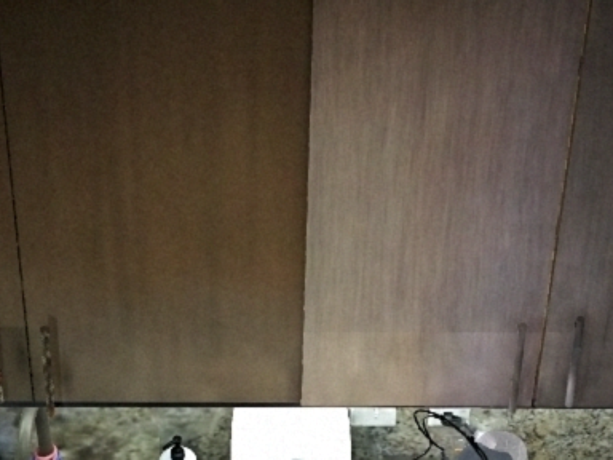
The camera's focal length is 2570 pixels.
distance between pixel (130, 305) and the cupboard door at pixel (462, 152): 0.6 metres
camera depth of pixel (5, 341): 3.9 metres
the cupboard door at pixel (462, 152) depth value: 3.6 metres
